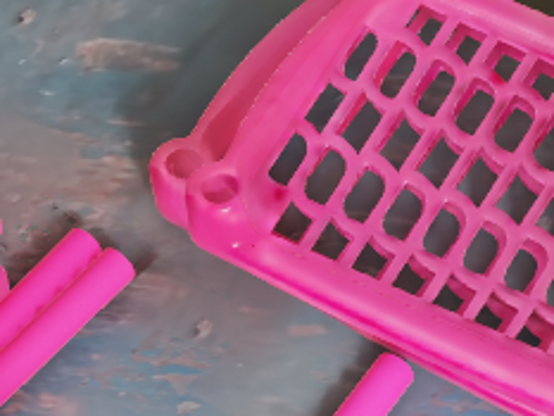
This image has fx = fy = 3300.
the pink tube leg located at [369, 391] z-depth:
2.04m
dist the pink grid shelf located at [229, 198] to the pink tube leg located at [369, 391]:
0.16m
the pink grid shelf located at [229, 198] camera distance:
2.11m
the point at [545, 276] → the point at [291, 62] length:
0.23m
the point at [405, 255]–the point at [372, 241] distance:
0.06m
